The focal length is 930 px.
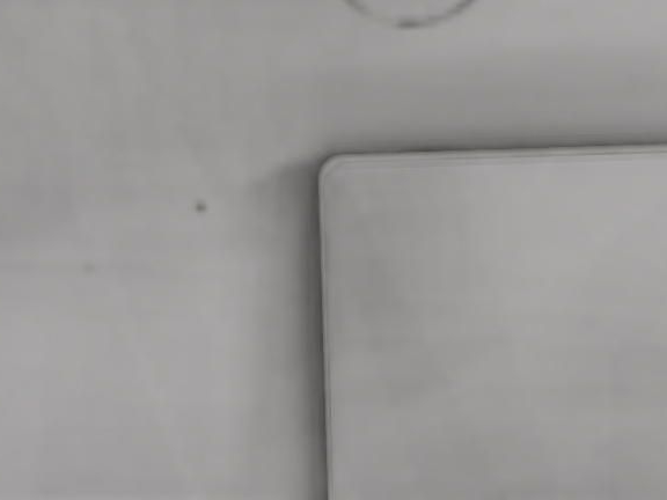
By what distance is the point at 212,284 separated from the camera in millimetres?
124

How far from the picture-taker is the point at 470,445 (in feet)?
0.38

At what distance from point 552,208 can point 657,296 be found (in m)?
0.02

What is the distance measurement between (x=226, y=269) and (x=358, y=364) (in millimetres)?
23

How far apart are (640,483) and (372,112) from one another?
58 mm

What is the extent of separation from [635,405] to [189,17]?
0.241 ft

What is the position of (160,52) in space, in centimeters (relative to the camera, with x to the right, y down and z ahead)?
(-2.2, -2.5, 11.9)

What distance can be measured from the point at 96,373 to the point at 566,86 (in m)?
0.07

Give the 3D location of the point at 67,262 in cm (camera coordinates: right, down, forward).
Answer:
(-3.5, 0.2, 12.3)

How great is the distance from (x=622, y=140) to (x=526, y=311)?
2.8 cm

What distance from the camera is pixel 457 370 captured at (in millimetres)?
113

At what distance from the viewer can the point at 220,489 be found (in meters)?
0.13

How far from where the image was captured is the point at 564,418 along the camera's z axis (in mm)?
115

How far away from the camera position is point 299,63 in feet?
0.39

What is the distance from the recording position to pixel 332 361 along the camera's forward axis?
11.2 centimetres

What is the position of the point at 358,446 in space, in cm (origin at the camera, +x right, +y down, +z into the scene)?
(0.3, 2.4, 11.4)

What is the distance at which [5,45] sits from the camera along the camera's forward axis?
118mm

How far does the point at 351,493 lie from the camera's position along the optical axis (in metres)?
0.12
